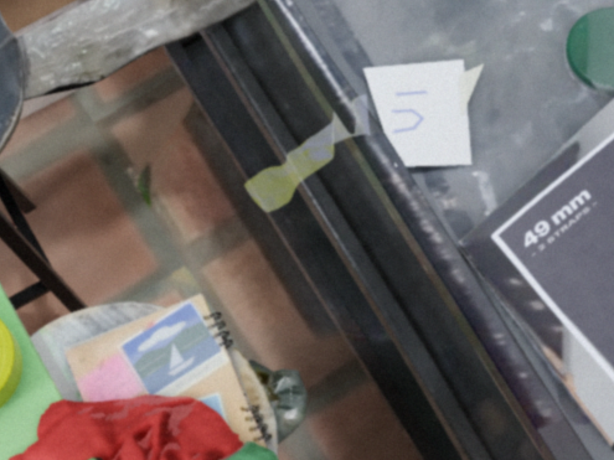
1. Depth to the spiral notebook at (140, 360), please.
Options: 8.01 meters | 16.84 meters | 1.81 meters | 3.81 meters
1.81 meters
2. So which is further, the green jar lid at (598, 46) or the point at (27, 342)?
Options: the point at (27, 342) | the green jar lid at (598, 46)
the point at (27, 342)
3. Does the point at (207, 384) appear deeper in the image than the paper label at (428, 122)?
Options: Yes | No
Yes
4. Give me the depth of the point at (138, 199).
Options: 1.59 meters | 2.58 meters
2.58 meters
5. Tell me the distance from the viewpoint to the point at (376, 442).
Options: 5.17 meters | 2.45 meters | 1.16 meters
2.45 meters
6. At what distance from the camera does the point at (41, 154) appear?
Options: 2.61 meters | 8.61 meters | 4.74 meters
2.61 meters
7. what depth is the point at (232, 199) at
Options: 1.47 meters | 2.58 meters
2.58 meters
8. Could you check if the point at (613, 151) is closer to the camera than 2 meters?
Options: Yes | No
Yes
